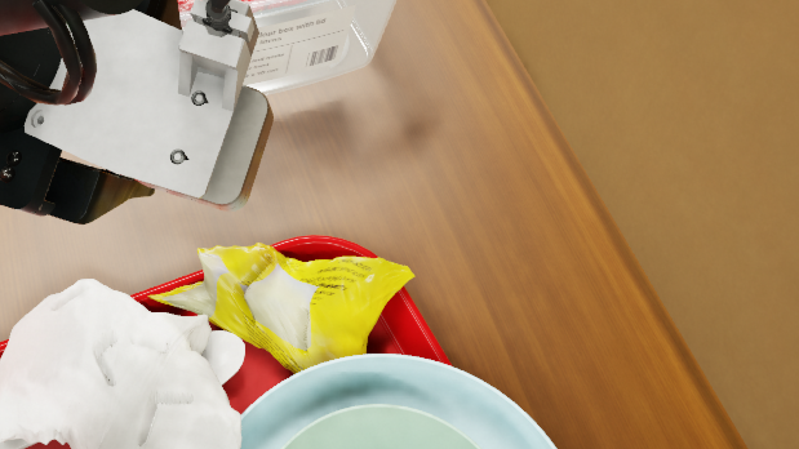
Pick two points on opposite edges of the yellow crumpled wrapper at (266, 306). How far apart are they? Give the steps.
True size ≈ 11.4 cm
Endpoints: (162, 293), (376, 320)
Size in the image = √((376 − 162)² + (320 − 293)²) = 216 px
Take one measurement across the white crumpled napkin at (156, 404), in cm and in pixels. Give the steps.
True size ≈ 12.8 cm
Endpoints: (8, 342), (241, 441)
Size in the image = √((241 − 8)² + (441 − 342)²) = 253 px
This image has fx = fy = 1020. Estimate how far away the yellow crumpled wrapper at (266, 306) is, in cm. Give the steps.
Depth = focal length × true size / size in the image = 1020 × 11.4 / 216 = 53.8 cm
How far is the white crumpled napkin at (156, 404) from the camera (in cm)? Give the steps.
Depth = focal length × true size / size in the image = 1020 × 12.8 / 253 = 51.6 cm
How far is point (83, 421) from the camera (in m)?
0.480
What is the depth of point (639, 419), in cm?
55.0
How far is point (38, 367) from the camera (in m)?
0.498
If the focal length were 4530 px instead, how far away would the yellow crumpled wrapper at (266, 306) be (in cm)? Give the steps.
Depth = focal length × true size / size in the image = 4530 × 11.4 / 216 = 239.1 cm
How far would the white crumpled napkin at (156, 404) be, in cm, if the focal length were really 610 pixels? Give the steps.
Depth = focal length × true size / size in the image = 610 × 12.8 / 253 = 30.9 cm
